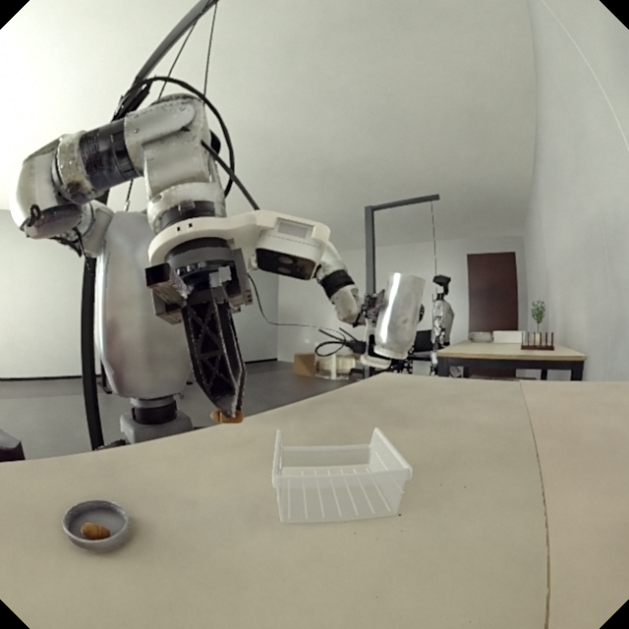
- Given the cylindrical container at pixel 401,327 and the translucent box at pixel 304,490, return the one closer to the camera.
- the translucent box
- Which one is closer to the lens, point 423,576 or point 168,111, in this image?
- point 423,576
- What distance is point 149,125 from the camera at (centimetres)?
- 16.3 centimeters
- Distance of the cylindrical container at pixel 401,327 relative to the translucent box at pixel 304,490 (centimetres)?
- 24.2 centimeters
